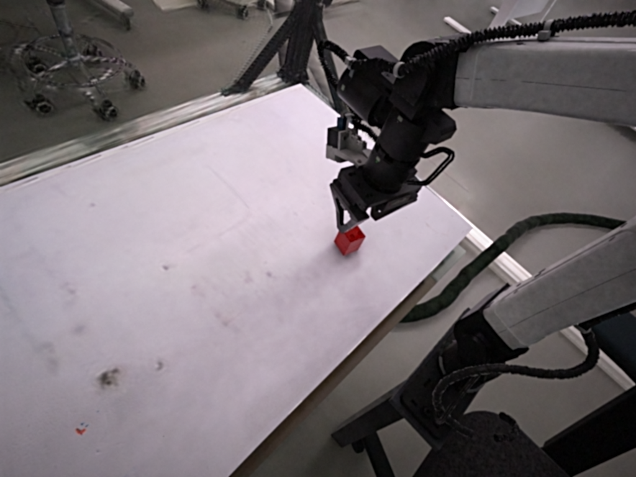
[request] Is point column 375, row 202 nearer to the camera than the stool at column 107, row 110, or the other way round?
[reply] point column 375, row 202
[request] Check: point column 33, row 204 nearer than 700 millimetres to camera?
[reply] yes
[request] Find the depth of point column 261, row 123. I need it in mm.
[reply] 753
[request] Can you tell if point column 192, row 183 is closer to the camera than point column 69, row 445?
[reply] no
